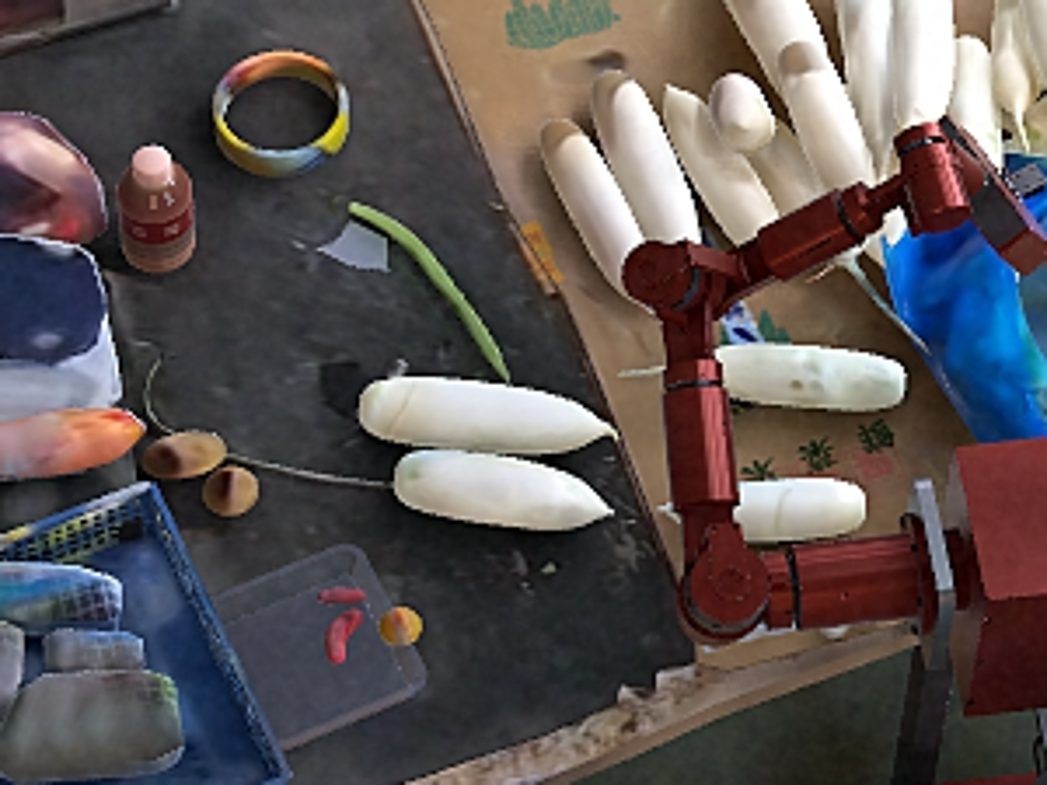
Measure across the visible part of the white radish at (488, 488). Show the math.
Actual size ≈ 21.3 cm
Edges: (395, 477), (602, 503)
Apparent size = √((602 - 395)² + (503 - 477)²) = 209 px
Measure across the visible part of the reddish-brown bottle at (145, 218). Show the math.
Actual size ≈ 7.9 cm
Edges: (119, 221), (194, 213)
Apparent size = √((194 - 119)² + (221 - 213)²) = 75 px
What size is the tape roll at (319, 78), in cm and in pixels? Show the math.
Actual size ≈ 14.5 cm
Edges: (213, 115), (348, 115)
Apparent size = 348 - 213 = 135 px
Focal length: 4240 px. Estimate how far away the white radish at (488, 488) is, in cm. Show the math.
Depth = focal length · actual size / apparent size = 4240 · 21.3 / 209 = 432.1 cm
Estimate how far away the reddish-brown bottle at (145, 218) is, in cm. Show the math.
Depth = focal length · actual size / apparent size = 4240 · 7.9 / 75 = 446.6 cm
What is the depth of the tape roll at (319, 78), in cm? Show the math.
Depth = focal length · actual size / apparent size = 4240 · 14.5 / 135 = 455.4 cm
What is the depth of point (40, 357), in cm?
435.6
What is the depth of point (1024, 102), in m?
4.546
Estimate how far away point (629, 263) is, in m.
4.083
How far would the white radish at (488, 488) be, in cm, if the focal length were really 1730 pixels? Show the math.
Depth = focal length · actual size / apparent size = 1730 · 21.3 / 209 = 176.3 cm
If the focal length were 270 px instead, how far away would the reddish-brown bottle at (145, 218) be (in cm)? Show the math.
Depth = focal length · actual size / apparent size = 270 · 7.9 / 75 = 28.4 cm
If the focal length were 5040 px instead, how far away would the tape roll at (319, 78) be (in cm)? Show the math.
Depth = focal length · actual size / apparent size = 5040 · 14.5 / 135 = 541.3 cm
